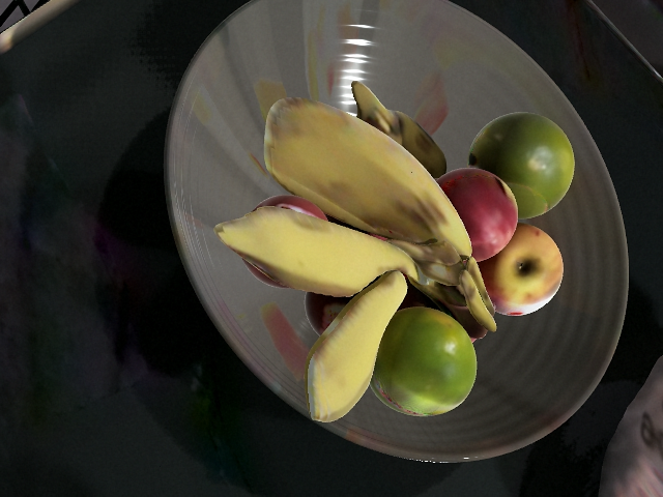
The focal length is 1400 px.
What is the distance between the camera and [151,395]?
90.1cm

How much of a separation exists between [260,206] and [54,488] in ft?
0.743

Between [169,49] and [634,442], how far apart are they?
1.419 feet

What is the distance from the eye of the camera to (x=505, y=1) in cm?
117.3

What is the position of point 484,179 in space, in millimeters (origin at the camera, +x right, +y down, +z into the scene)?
(103, -46, 942)

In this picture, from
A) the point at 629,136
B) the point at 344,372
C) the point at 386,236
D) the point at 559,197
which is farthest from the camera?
the point at 629,136

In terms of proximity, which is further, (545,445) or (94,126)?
(545,445)

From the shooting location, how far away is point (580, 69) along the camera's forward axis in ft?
3.879

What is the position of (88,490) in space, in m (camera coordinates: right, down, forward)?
(-0.149, 0.149, 0.859)

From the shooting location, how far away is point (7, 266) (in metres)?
0.890

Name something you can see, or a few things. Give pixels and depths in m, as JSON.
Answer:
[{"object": "red apple", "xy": [483, 221], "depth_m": 0.931}]

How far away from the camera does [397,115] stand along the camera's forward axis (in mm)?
1032

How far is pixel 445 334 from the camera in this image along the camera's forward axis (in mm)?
890

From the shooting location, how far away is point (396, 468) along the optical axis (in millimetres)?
960

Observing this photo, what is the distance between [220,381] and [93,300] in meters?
0.099

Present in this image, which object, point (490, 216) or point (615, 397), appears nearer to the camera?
point (490, 216)

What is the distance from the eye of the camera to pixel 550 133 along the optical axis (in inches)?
38.90

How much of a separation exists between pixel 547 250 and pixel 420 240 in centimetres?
11.0
